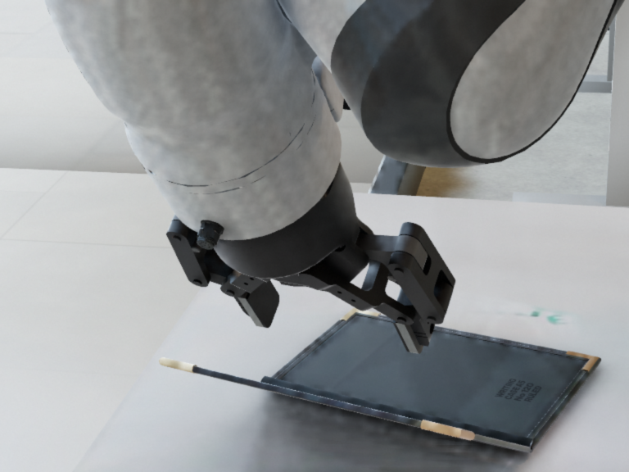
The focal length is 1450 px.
The camera is separated from the black diary near (397, 387) by 109 cm.
The distance between the camera and pixel (595, 243) comes out to 135 cm.
Seen from the camera, of pixel (428, 155) and pixel (200, 378) the further one is pixel (200, 378).
Measured in 3D, the distance from the black diary near (397, 387) to pixel (536, 374) is 11 cm.
The straight-line distance between pixel (428, 155) and pixel (393, 448) is 51 cm.
The range from the camera to pixel (317, 444) is 103 cm.
The camera depth at pixel (393, 448) is 102 cm.
The direct distance between pixel (595, 243) and pixel (200, 378) works out to 43 cm.
